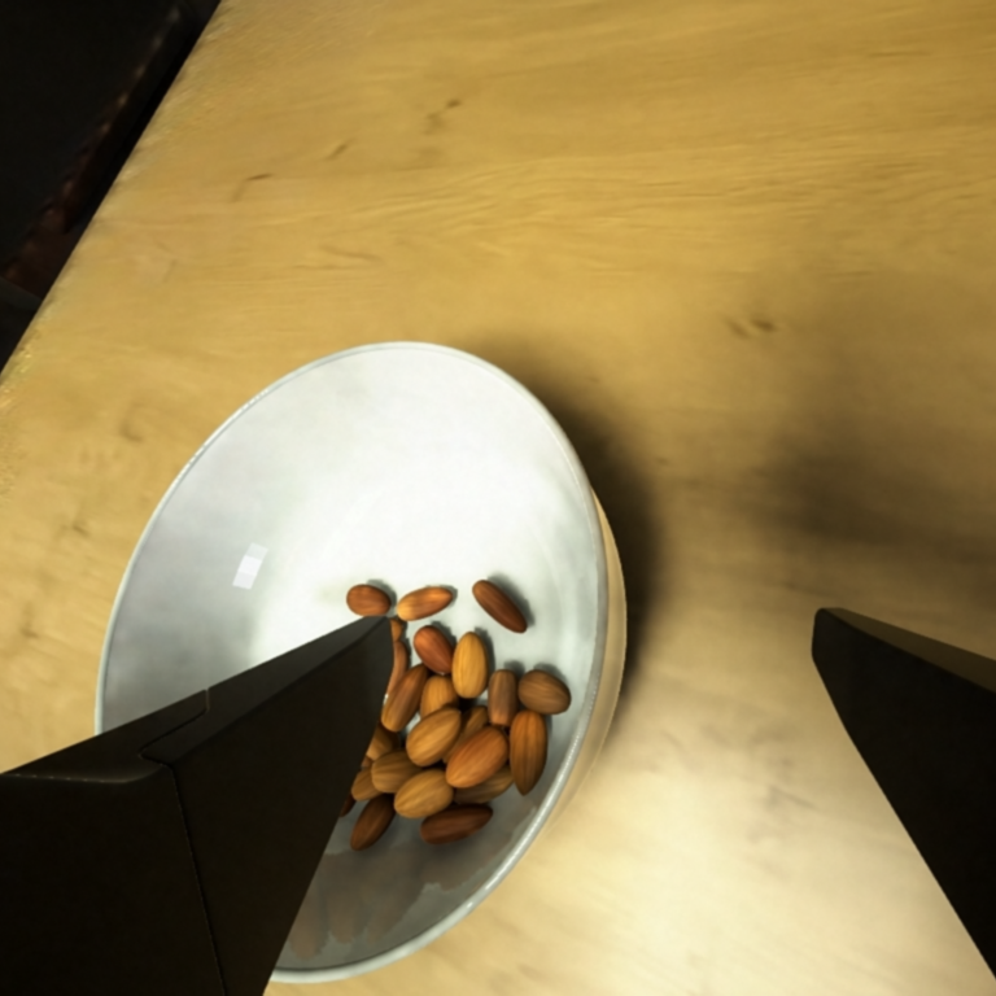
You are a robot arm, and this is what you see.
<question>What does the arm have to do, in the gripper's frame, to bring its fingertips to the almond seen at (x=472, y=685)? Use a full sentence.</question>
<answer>To touch the almond seen at (x=472, y=685), the robot must shift its gripper 39 millimeters to the left, 61 millimeters down and 78 millimeters forward.</answer>
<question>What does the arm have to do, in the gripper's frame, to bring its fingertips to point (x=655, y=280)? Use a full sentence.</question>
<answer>To touch point (x=655, y=280), the robot must shift its gripper 33 millimeters to the right, 81 millimeters up and 166 millimeters forward.</answer>
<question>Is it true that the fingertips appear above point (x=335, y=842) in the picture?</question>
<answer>Yes.</answer>
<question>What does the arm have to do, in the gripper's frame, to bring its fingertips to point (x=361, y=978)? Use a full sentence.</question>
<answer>To touch point (x=361, y=978), the robot must shift its gripper 76 millimeters to the left, 155 millimeters down and 48 millimeters forward.</answer>
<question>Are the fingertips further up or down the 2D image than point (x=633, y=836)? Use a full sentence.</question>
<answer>The fingertips are further up in the 2D image.</answer>
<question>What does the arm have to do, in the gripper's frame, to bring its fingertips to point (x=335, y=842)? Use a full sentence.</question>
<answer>To touch point (x=335, y=842), the robot must shift its gripper 83 millimeters to the left, 107 millimeters down and 57 millimeters forward.</answer>
